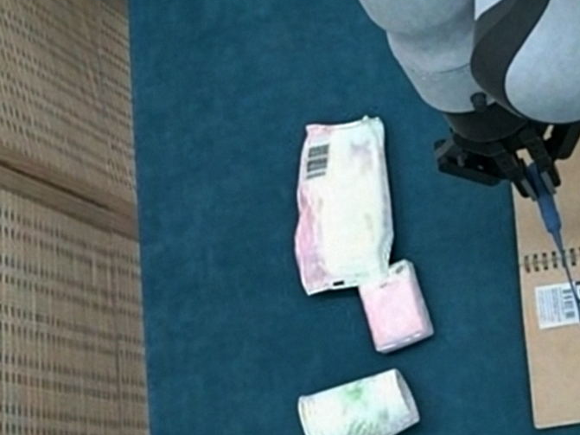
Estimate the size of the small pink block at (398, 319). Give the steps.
Actual span ≈ 6.6 cm
Edges: (385, 278), (406, 344)
Span in the image = √((406 − 385)² + (344 − 278)²) = 69 px
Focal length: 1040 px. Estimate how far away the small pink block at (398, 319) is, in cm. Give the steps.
Distance = focal length × actual span ÷ span in the image = 1040 × 6.6 ÷ 69 = 99.5 cm
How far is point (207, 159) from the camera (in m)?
1.114
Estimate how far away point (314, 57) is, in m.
1.091
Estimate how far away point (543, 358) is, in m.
0.939
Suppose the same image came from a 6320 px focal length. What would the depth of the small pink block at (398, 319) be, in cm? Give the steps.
Distance = focal length × actual span ÷ span in the image = 6320 × 6.6 ÷ 69 = 604.5 cm
